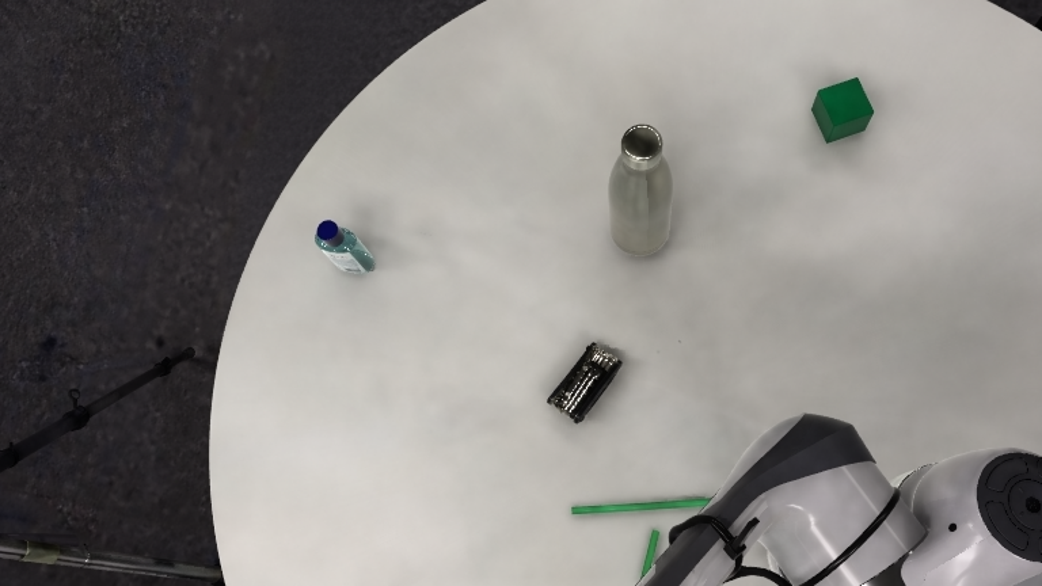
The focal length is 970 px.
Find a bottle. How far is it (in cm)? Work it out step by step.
Pixel: (631, 206)
Endpoints: (609, 204), (671, 204)
Apparent span = 671 - 609 = 62 px
True span ≈ 6.5 cm
Depth = focal length · true span / apparent span = 970 · 6.5 / 62 = 101.7 cm
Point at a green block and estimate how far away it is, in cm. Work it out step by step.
Pixel: (836, 113)
Endpoints: (815, 119), (869, 101)
Apparent span = √((869 - 815)² + (119 - 101)²) = 57 px
True span ≈ 6.6 cm
Depth = focal length · true span / apparent span = 970 · 6.6 / 57 = 112.3 cm
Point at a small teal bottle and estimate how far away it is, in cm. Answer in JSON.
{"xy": [348, 259], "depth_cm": 113.8}
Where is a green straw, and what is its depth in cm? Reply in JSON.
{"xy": [619, 509], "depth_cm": 107.1}
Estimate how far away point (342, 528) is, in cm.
110.9
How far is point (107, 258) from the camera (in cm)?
206.1
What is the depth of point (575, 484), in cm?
109.2
